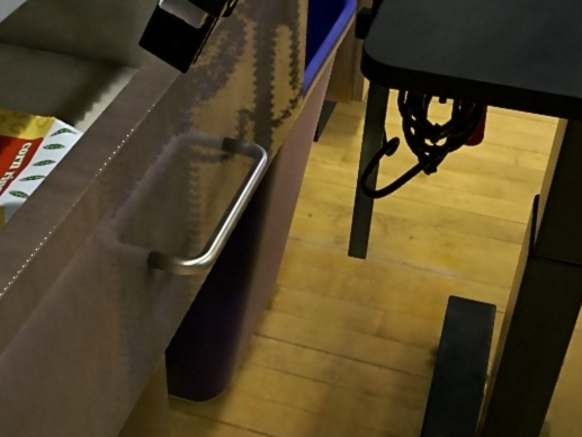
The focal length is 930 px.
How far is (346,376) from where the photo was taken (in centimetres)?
136.4

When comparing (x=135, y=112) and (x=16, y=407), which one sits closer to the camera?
(x=16, y=407)

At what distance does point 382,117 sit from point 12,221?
43.7cm

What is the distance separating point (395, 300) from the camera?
4.897 ft

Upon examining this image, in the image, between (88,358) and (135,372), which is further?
(135,372)

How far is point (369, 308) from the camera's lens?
147.6 cm

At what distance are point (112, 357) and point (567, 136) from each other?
1.671 feet

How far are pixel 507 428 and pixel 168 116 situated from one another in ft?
2.39

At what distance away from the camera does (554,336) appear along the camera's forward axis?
3.057 ft

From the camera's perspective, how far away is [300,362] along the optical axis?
1.38m

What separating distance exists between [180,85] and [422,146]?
27.1 cm

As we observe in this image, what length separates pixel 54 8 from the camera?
25.72 inches

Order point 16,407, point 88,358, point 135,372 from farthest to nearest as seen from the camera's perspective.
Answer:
1. point 135,372
2. point 88,358
3. point 16,407

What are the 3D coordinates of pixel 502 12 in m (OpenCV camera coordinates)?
(0.120, -0.117, 0.532)

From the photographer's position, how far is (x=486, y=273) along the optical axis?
1551 millimetres

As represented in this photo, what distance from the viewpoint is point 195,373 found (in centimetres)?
126.5

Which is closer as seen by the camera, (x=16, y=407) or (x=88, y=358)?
(x=16, y=407)

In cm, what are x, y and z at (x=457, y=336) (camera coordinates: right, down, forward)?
(23.4, 16.5, 132.2)

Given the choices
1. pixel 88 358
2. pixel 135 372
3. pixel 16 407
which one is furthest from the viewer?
pixel 135 372

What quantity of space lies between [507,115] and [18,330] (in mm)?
1710

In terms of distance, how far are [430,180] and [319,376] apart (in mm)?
534

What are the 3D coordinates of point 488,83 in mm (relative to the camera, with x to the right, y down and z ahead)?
(99, -68, 473)

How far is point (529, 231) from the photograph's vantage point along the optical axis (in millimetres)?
928
